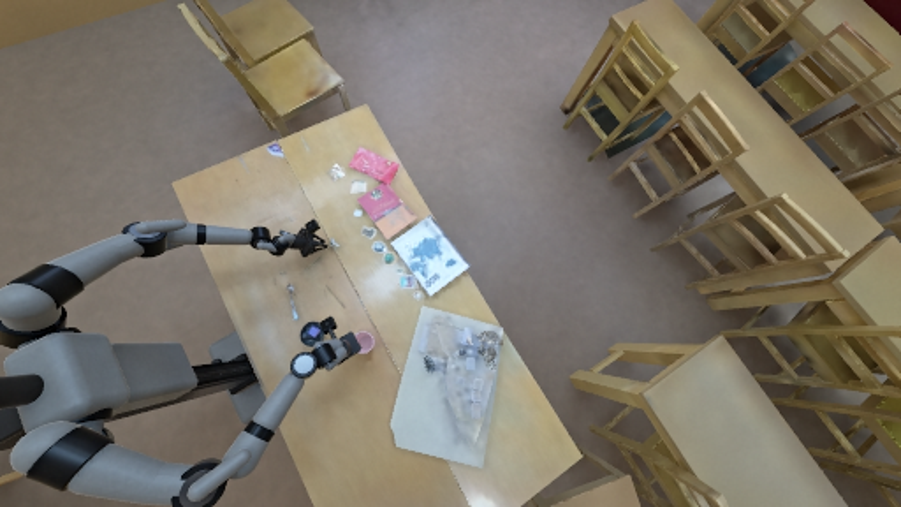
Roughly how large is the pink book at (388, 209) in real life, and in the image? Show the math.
Real size ≈ 22.5 cm
Endpoints: (373, 189), (402, 229)
Apparent size = sqrt((402 - 373)^2 + (229 - 189)^2) = 49 px
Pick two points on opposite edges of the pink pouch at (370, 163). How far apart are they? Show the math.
Real size ≈ 20.7 cm
Endpoints: (353, 155), (394, 175)
Apparent size = sqrt((394 - 353)^2 + (175 - 155)^2) = 46 px
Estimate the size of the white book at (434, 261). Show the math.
Real size ≈ 27.7 cm
Endpoints: (410, 228), (450, 281)
Apparent size = sqrt((450 - 410)^2 + (281 - 228)^2) = 66 px
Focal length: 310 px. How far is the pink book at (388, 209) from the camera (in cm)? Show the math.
Depth = focal length * real size / apparent size = 310 * 22.5 / 49 = 142.3 cm
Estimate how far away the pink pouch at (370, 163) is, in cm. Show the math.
Depth = focal length * real size / apparent size = 310 * 20.7 / 46 = 139.5 cm
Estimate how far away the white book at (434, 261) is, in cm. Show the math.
Depth = focal length * real size / apparent size = 310 * 27.7 / 66 = 130.1 cm
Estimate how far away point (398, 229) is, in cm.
132.9
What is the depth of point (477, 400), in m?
1.14
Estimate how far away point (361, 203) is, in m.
1.34
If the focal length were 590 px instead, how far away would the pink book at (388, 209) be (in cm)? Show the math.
Depth = focal length * real size / apparent size = 590 * 22.5 / 49 = 270.9 cm
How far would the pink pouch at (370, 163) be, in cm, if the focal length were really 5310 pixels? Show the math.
Depth = focal length * real size / apparent size = 5310 * 20.7 / 46 = 2389.5 cm
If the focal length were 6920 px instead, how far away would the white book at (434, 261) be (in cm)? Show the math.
Depth = focal length * real size / apparent size = 6920 * 27.7 / 66 = 2904.3 cm
